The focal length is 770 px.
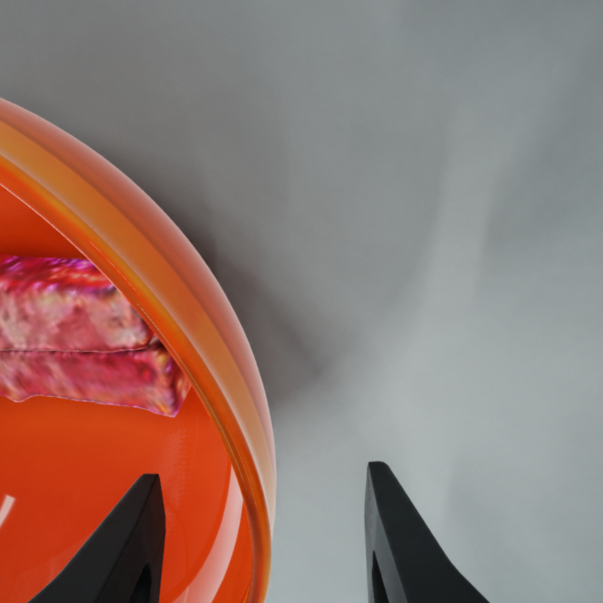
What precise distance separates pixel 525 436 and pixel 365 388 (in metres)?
0.04

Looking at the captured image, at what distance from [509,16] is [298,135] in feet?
0.15

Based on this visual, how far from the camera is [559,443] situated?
170mm

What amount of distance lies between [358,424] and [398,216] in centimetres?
5.8

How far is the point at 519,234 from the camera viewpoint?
14.7 cm

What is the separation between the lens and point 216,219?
0.17m

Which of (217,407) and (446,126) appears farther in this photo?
(446,126)

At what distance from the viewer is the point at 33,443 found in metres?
0.21

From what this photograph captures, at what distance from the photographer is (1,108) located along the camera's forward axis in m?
0.12

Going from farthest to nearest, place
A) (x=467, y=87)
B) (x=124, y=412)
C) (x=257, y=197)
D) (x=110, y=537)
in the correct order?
1. (x=124, y=412)
2. (x=257, y=197)
3. (x=467, y=87)
4. (x=110, y=537)

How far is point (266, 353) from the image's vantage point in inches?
7.26

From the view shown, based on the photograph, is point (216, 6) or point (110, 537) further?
point (216, 6)

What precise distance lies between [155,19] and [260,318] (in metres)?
0.07

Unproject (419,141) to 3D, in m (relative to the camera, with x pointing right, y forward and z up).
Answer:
(0.022, 0.144, 0.030)

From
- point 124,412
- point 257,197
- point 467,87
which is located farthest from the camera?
point 124,412

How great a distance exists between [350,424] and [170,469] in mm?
48

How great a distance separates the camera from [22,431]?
0.697ft

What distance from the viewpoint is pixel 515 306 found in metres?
0.15

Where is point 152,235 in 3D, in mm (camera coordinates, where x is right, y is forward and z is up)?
(-23, 121, 10)

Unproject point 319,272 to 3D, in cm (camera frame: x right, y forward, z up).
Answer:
(0.4, 16.7, 0.6)

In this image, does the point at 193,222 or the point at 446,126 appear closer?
the point at 446,126

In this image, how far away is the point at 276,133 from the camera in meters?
0.15

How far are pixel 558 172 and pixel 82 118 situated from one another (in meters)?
0.10
